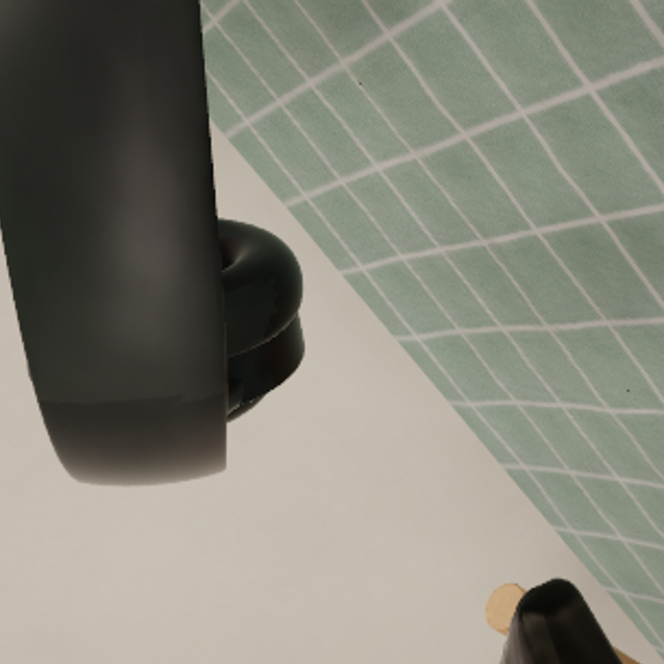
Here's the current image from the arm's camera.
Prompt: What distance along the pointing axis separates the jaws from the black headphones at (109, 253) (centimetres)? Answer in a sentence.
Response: Ignoring sideways offset, the black headphones at (109, 253) is ahead of the fingertips along the gripper's pointing direction by 5.0 centimetres.

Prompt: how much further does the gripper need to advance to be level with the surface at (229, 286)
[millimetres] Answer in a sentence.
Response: Along where the gripper points, the separation between its tips and the surface at (229, 286) is 135 millimetres.

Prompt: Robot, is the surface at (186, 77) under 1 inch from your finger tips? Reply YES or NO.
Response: NO

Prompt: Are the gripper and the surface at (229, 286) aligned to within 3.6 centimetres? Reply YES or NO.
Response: NO

